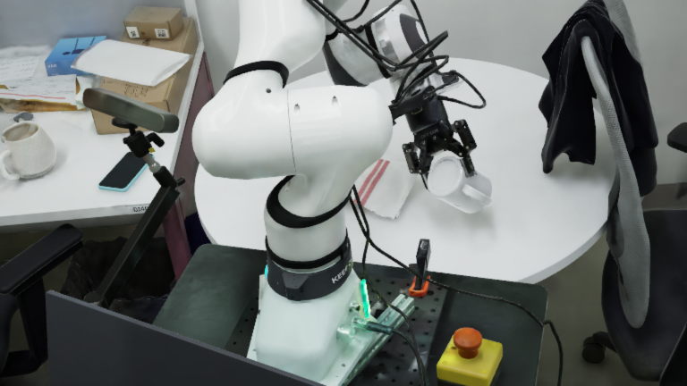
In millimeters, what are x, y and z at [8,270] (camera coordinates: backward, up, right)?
(-1941, -159, -687)

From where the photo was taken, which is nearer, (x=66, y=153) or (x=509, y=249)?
(x=509, y=249)

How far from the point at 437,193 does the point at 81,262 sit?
1137mm

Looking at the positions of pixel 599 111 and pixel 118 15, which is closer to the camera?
pixel 118 15

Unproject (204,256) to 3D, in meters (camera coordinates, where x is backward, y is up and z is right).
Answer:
(-1.625, -0.110, -0.239)

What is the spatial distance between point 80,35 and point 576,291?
1566 mm

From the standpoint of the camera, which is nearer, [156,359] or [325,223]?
[156,359]

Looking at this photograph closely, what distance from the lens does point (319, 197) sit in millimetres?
1216

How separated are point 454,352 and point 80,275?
4.599 ft

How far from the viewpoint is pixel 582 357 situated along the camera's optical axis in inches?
98.35

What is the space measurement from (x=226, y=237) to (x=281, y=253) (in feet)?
1.987

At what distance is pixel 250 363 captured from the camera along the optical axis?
0.910 meters

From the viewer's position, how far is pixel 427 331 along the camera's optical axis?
141.9 cm

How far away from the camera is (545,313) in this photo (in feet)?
4.745

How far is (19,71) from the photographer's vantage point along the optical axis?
2.539 metres

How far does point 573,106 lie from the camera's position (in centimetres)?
178.5

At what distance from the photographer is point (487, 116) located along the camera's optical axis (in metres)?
2.140
